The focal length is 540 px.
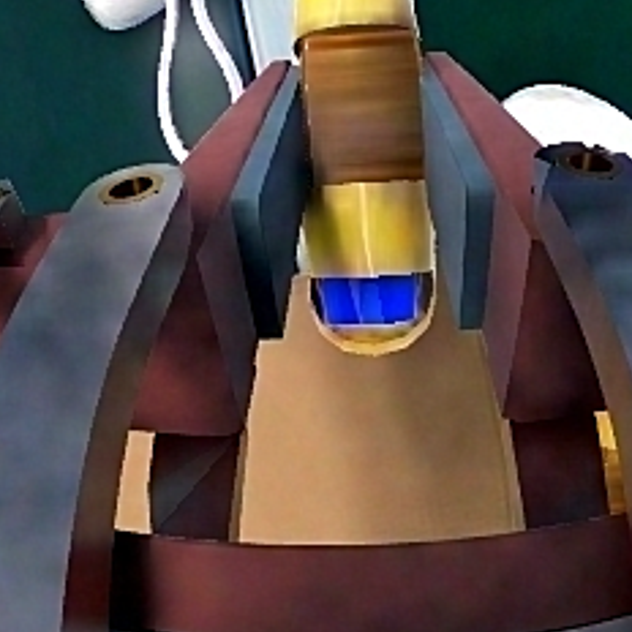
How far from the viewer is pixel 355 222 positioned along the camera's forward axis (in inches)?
3.36

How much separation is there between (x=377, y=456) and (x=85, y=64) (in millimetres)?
198

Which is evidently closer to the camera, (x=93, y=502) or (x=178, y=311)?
(x=93, y=502)

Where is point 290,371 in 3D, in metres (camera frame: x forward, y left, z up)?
(0.196, 0.009, -0.020)

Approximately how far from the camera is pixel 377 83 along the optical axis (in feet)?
0.273

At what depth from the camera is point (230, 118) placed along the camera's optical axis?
2.78 inches

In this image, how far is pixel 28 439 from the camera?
0.023m

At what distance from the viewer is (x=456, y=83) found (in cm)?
7.6

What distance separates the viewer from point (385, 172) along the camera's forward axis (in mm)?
86

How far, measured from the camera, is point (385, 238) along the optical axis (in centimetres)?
8.6

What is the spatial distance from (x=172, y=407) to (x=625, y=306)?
0.043m

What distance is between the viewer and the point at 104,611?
20 millimetres

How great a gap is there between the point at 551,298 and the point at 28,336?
3.9cm

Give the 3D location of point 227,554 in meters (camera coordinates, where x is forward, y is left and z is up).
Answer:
(0.023, 0.004, -0.011)

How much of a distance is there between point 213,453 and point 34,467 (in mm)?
35

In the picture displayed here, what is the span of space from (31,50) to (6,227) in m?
0.212

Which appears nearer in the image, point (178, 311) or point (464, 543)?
point (464, 543)

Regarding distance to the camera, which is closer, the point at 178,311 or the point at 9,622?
the point at 9,622

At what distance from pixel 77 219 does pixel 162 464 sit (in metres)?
0.027

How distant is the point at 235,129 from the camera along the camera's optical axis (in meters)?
0.067

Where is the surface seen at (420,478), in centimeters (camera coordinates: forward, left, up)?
(19.6, -3.8, -6.2)
